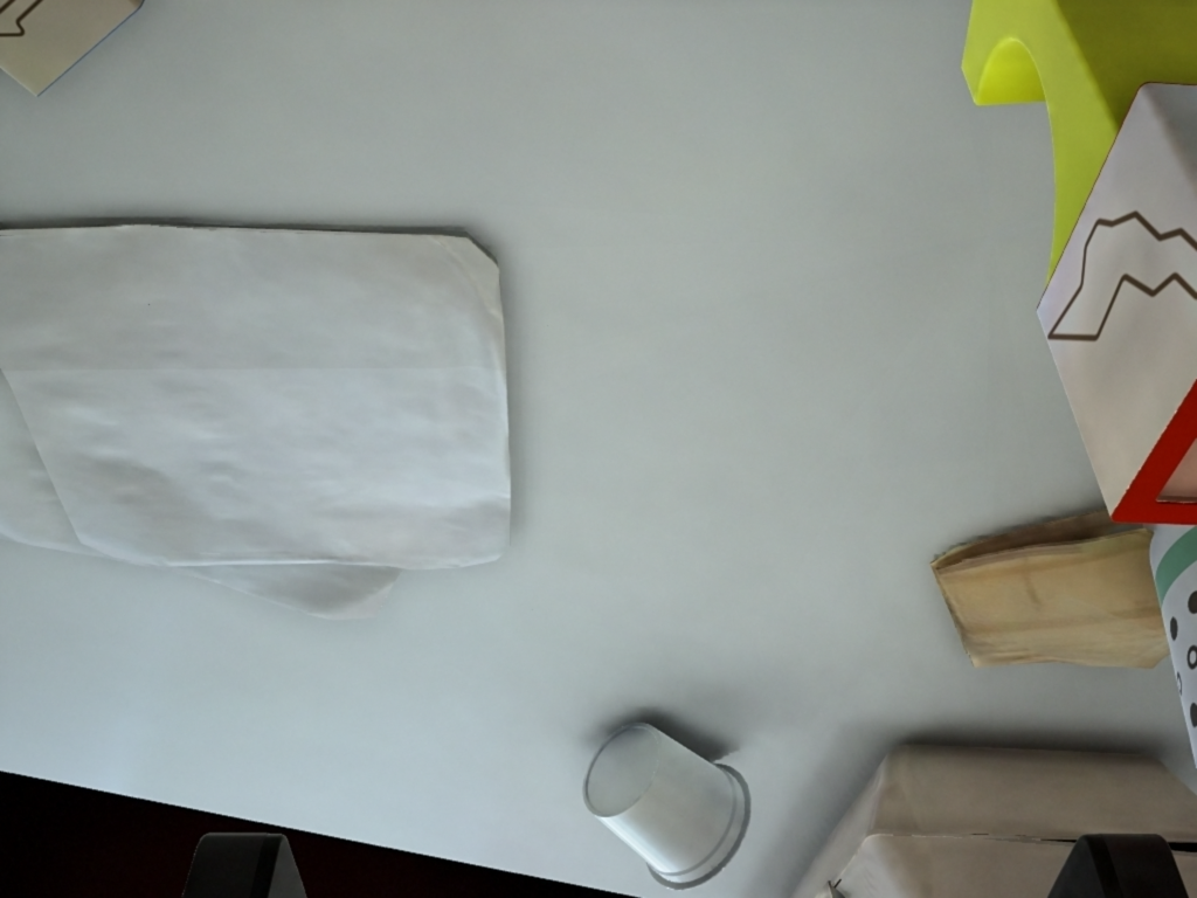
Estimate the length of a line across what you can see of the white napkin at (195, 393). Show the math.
Physical span ≈ 12.5 cm
Edge pixels: (13, 392), (507, 397)
Span in pixels = √((507 − 13)² + (397 − 392)²) = 494 px
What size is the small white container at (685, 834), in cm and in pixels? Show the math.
Physical span ≈ 6.2 cm
Edge pixels: (608, 736), (731, 860)
Span in pixels = √((731 − 608)² + (860 − 736)²) = 175 px
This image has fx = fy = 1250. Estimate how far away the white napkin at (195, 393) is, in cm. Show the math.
Depth = focal length × physical span / span in pixels = 1250 × 12.5 / 494 = 31.6 cm
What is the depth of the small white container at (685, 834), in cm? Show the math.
Depth = focal length × physical span / span in pixels = 1250 × 6.2 / 175 = 44.3 cm
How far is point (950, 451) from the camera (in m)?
0.347
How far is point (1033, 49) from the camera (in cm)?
15.4
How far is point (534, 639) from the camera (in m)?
0.417
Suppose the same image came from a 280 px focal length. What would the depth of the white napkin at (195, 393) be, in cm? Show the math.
Depth = focal length × physical span / span in pixels = 280 × 12.5 / 494 = 7.1 cm
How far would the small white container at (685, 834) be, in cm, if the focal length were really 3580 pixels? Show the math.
Depth = focal length × physical span / span in pixels = 3580 × 6.2 / 175 = 126.8 cm
